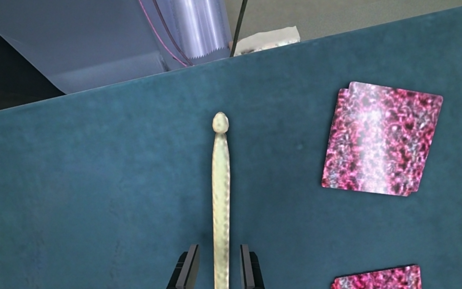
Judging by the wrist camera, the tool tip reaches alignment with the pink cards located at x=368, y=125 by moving up.
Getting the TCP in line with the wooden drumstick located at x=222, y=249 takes 0.2 cm to the right and 0.5 cm up.
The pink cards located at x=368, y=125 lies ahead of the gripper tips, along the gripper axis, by 1.8 cm.
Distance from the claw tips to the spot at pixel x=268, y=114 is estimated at 13.5 cm.
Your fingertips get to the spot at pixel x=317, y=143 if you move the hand 9.2 cm to the right, 9.8 cm up and 2.2 cm forward.
